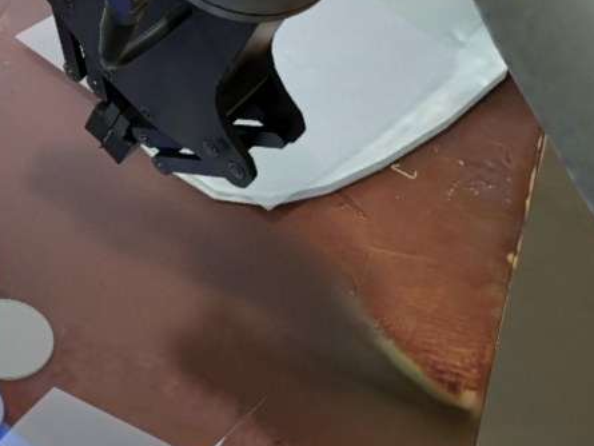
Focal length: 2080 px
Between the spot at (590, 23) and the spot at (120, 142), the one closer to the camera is the spot at (590, 23).
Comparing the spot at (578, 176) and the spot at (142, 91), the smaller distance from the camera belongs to the spot at (578, 176).
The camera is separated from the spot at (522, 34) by 35.4 cm.
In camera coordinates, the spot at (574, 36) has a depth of 34.3 cm.
